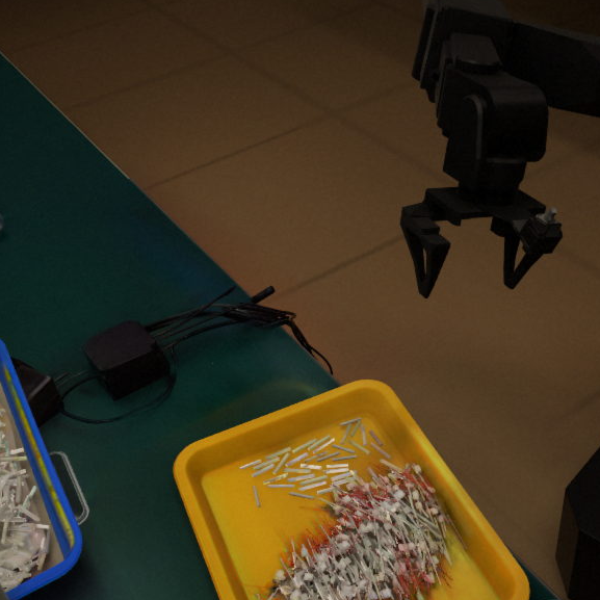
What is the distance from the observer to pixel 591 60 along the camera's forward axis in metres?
1.00

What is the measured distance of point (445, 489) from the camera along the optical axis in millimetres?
854

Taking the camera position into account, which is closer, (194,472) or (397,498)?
(397,498)

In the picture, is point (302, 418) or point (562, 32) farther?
point (562, 32)

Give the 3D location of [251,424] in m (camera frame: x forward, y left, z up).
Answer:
(0.945, 0.055, -0.140)

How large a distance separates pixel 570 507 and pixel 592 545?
0.07m

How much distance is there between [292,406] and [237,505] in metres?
0.13

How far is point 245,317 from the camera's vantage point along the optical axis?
110.9 centimetres

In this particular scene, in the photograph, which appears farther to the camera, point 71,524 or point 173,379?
point 173,379

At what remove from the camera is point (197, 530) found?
0.84m

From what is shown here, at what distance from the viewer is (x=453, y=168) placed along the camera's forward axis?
0.80 metres

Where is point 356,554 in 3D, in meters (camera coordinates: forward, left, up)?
(0.813, -0.054, -0.246)

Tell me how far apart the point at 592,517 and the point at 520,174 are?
85.1cm

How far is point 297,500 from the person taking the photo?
89.5cm

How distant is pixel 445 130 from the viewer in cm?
82.1

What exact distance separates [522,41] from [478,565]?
0.63 meters

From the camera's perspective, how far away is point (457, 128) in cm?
78.5
